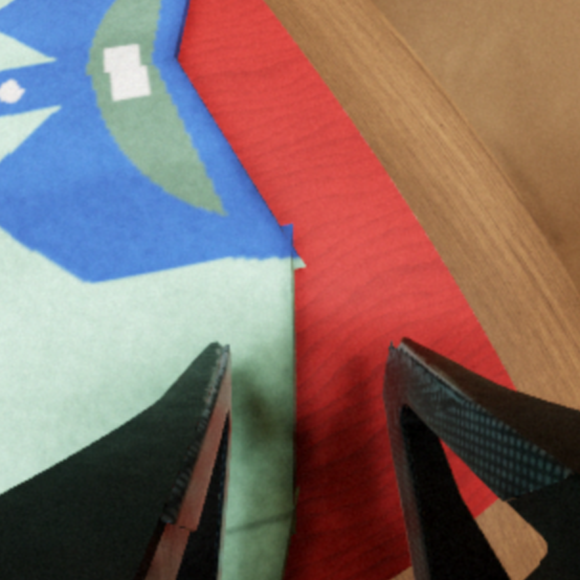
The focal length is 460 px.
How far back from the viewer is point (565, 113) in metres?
0.19

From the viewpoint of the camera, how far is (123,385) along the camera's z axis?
0.10 meters

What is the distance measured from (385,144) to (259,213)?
0.492 ft

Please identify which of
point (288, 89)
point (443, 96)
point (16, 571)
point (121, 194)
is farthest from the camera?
point (443, 96)

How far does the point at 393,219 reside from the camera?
130mm

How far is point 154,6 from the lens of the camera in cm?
12.8

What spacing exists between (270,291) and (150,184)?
0.04 m

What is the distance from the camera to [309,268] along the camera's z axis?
0.12 m

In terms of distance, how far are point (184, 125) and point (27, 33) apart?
0.07 m

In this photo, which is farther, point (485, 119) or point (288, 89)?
point (485, 119)

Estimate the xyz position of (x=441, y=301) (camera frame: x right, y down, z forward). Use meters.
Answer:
(0.043, 0.005, 0.126)

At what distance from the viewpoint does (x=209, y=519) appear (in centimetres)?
7.4

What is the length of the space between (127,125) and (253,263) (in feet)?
0.18

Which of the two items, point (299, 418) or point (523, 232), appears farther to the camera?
point (523, 232)

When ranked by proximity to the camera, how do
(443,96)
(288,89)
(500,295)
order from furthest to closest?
1. (443,96)
2. (500,295)
3. (288,89)

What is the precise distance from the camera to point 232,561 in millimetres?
97

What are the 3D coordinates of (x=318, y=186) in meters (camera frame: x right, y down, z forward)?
(0.008, -0.029, 0.128)

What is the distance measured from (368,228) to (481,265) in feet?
0.44

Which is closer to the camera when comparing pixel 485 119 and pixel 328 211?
pixel 328 211

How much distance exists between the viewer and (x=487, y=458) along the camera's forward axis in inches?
2.16

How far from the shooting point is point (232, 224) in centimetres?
11.6

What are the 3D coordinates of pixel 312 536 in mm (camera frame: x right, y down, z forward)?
(7, 64, 105)

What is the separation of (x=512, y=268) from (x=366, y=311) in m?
0.15
